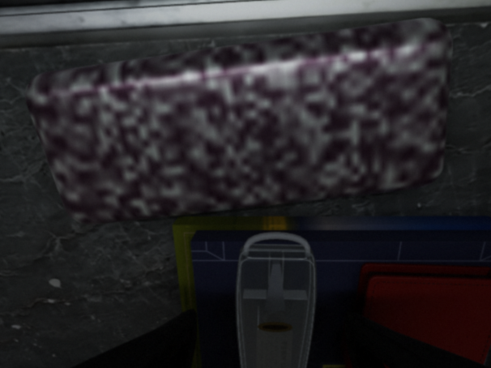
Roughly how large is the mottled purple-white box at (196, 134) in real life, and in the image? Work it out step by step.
True size ≈ 18.6 cm
Edges: (45, 156), (448, 99)
Apparent size = √((448 − 45)² + (156 − 99)²) = 407 px
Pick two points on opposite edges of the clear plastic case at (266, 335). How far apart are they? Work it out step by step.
True size ≈ 4.1 cm
Edges: (237, 335), (311, 335)
Apparent size = 311 − 237 = 74 px
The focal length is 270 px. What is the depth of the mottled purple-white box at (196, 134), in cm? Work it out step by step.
Distance = focal length × true size ÷ apparent size = 270 × 18.6 ÷ 407 = 12.3 cm
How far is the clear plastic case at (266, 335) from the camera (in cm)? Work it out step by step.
Distance = focal length × true size ÷ apparent size = 270 × 4.1 ÷ 74 = 15.0 cm
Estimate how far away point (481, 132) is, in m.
0.158
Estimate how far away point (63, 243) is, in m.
0.184
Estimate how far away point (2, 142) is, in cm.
16.4
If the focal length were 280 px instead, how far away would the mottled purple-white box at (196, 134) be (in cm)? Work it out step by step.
Distance = focal length × true size ÷ apparent size = 280 × 18.6 ÷ 407 = 12.8 cm
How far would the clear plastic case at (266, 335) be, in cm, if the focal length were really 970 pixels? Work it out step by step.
Distance = focal length × true size ÷ apparent size = 970 × 4.1 ÷ 74 = 53.7 cm
